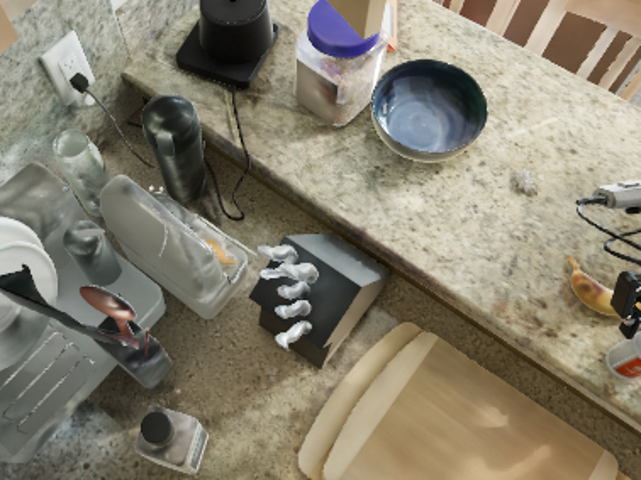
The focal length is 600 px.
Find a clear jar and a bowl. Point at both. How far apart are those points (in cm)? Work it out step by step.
Clear jar: pixel (331, 94), depth ≈ 97.1 cm
Bowl: pixel (438, 92), depth ≈ 103.8 cm
Gap across the image ≈ 19.5 cm
Depth gap = 103.8 - 97.1 = 6.7 cm
Straight-line distance = √(gap across the image² + depth gap²) = √(19.5² + 6.7²) = 20.6 cm
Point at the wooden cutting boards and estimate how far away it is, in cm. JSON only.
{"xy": [424, 409], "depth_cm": 91.9}
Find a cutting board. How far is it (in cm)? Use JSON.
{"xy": [367, 373], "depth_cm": 96.1}
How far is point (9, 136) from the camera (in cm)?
98.4
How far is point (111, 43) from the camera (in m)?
1.047
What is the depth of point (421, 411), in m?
0.918
